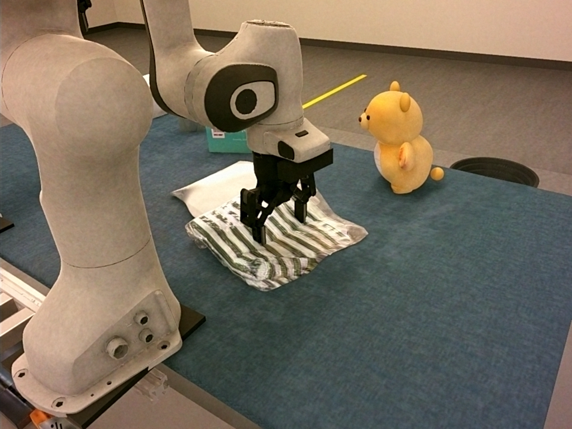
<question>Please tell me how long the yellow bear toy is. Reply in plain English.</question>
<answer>From one end to the other, the yellow bear toy is roughly 198 mm.</answer>
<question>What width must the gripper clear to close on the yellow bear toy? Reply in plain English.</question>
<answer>The width of the yellow bear toy is 95 mm.</answer>
